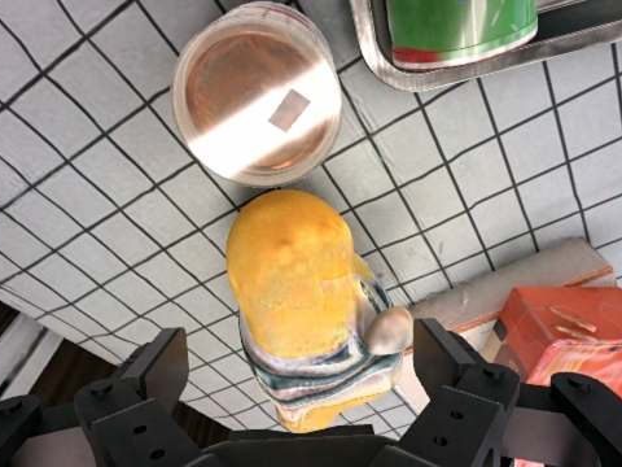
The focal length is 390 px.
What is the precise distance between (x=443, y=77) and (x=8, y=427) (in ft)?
0.791

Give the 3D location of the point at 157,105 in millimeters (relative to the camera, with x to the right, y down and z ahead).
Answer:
(-100, -83, 251)

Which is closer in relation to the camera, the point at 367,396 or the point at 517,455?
the point at 517,455

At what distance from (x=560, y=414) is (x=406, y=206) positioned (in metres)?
0.214

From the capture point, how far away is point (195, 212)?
0.983ft

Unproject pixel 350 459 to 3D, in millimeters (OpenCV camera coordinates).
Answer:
(7, 43, 73)

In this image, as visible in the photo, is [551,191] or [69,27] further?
[551,191]

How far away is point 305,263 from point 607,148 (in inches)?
9.11

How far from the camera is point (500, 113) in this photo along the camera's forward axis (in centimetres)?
25.7

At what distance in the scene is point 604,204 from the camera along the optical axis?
295 millimetres

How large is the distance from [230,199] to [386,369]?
0.543 ft

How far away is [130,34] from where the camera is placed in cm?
22.5

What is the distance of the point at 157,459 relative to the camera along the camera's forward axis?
6.6 cm

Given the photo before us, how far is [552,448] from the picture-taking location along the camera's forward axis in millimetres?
93

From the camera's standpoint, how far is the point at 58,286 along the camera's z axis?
1.113 feet

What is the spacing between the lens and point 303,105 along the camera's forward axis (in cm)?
18.4

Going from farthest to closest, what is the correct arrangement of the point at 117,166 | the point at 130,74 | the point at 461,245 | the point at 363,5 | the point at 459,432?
the point at 461,245 > the point at 117,166 > the point at 130,74 > the point at 363,5 > the point at 459,432
